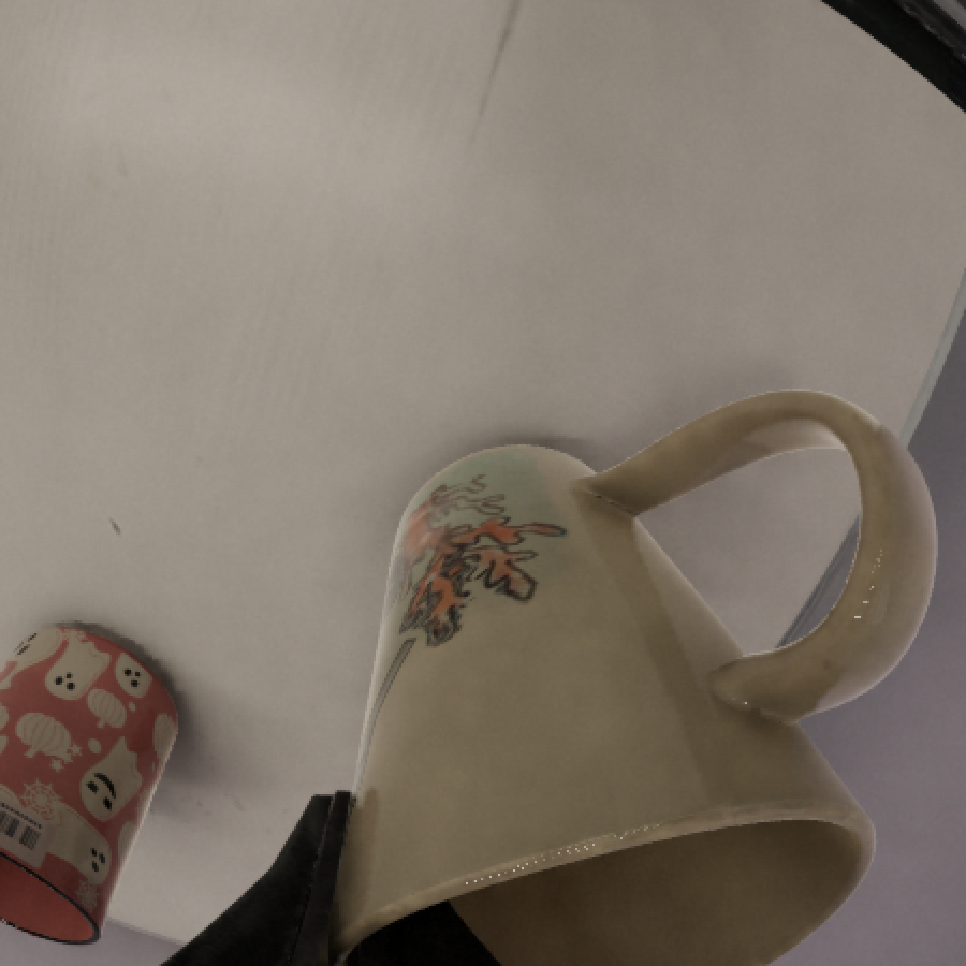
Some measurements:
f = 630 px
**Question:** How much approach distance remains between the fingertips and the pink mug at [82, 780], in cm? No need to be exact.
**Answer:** 8 cm.

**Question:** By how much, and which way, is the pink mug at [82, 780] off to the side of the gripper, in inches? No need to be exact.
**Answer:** Left by 4 in.

